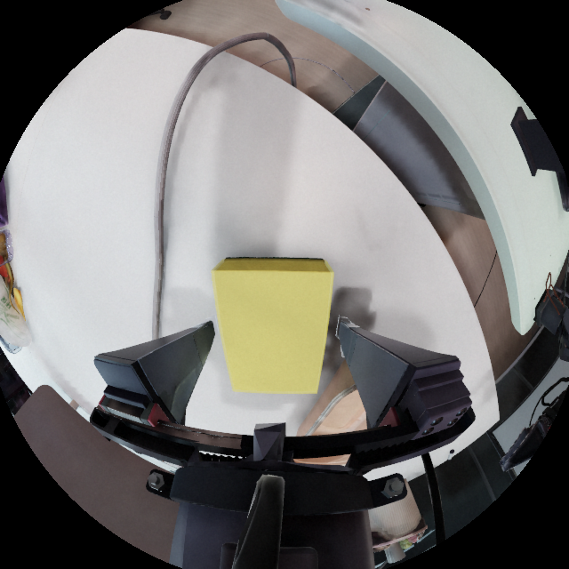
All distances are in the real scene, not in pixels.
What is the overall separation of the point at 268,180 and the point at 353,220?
0.064 m

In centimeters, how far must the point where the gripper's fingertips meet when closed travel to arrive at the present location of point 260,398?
11.7

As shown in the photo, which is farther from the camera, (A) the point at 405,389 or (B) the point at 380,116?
(B) the point at 380,116

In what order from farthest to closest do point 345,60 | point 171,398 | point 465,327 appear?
point 345,60 > point 465,327 > point 171,398

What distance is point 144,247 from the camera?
0.459ft

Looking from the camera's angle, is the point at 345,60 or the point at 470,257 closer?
the point at 345,60

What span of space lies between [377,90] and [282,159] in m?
0.876

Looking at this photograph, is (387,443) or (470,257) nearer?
(387,443)

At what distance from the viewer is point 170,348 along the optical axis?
0.084m

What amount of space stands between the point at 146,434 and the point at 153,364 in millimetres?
33

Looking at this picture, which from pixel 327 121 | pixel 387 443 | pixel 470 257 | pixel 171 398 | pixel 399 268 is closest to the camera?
pixel 387 443

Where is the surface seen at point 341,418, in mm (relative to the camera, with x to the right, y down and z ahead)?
(72, 167, 216)

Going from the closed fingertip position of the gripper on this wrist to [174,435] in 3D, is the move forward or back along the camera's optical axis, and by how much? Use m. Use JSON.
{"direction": "back", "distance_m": 0.080}

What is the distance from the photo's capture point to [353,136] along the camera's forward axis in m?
0.112

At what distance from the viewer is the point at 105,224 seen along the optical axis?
0.131 m

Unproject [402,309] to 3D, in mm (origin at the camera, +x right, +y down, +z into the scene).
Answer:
(103, 22, 161)

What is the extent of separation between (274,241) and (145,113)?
154mm

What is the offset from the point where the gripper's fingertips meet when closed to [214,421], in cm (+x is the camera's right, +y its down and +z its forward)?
(-8.8, 15.5, 8.7)

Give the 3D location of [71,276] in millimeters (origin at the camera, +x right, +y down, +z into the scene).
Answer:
(-243, -10, 148)

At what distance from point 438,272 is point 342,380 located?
0.125m

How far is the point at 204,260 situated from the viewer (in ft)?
0.475

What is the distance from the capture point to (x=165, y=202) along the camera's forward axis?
5.03 inches

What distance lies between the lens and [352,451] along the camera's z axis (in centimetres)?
5.1

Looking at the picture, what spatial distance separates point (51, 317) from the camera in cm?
17.2

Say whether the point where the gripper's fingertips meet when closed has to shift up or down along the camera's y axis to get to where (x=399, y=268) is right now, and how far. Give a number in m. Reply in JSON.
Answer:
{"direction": "up", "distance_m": 0.041}

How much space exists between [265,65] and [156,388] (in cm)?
114.5

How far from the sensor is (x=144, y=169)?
0.117 metres
